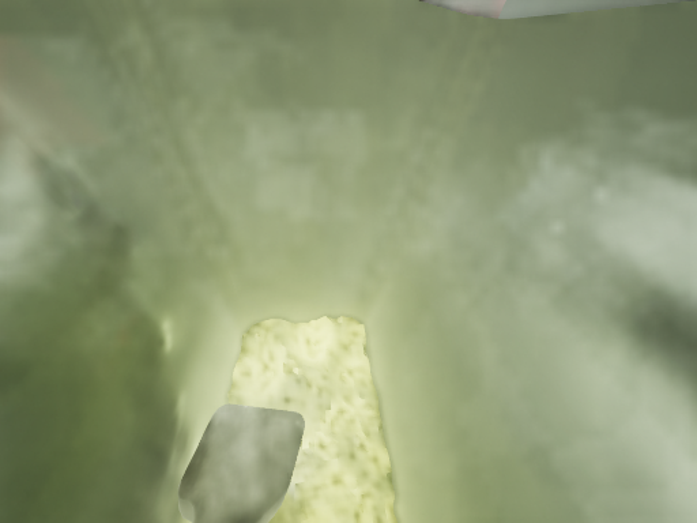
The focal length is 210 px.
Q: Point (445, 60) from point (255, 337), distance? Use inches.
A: The 3D distance between point (445, 60) and point (255, 337) comes to 22.9 inches.
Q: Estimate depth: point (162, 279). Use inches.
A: Point (162, 279) is at a depth of 9.1 inches.
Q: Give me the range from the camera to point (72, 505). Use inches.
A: From the lens, point (72, 505) is about 5.6 inches away.
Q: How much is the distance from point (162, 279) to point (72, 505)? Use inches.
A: Going straight from point (162, 279) to point (72, 505) covers 6.9 inches.
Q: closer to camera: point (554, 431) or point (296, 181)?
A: Checking point (554, 431) against point (296, 181), the one with less depth is point (554, 431).
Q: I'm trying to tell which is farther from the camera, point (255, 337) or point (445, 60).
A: Of point (255, 337) and point (445, 60), the camera is farther from point (255, 337).
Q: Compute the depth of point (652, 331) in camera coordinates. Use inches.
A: The z-distance from the camera to point (652, 331) is 4.0 inches.
